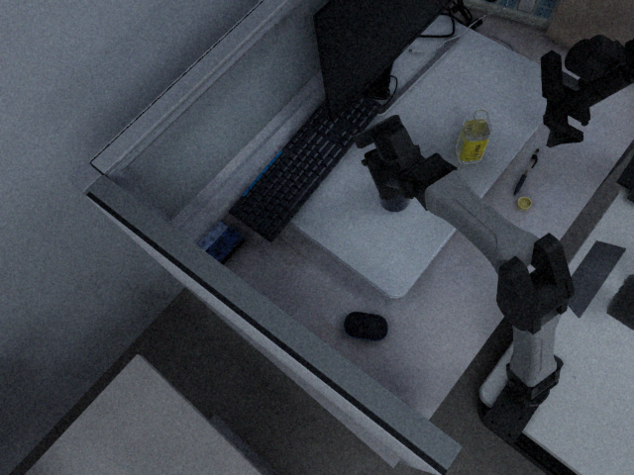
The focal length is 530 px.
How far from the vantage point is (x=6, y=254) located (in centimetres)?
121.8

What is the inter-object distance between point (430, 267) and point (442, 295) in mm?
69

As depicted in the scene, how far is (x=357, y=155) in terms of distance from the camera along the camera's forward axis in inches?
49.45

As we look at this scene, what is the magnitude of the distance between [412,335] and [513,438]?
10.83 inches

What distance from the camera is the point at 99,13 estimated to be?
3.411 ft

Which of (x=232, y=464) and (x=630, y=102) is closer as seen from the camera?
(x=232, y=464)

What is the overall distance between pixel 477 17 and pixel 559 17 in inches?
8.40

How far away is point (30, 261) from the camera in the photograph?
129.1cm

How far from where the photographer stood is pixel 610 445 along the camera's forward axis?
101.1 centimetres

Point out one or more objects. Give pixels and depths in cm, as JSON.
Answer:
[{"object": "mouse", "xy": [367, 324], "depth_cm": 111.7}, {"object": "black keyboard", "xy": [283, 184], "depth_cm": 122.3}, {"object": "clear bottle", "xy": [476, 129], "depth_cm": 110.0}]

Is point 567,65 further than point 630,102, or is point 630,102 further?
point 630,102

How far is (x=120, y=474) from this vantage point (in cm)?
109.2

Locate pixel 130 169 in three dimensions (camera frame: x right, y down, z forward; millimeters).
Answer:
(-327, -119, 922)

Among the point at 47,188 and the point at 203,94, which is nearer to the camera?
the point at 203,94

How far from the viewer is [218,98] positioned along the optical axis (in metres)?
0.998

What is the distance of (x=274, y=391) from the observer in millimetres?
1842

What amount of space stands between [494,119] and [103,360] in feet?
4.946

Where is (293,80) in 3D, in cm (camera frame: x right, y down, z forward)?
(-5.2, -35.0, 117.2)
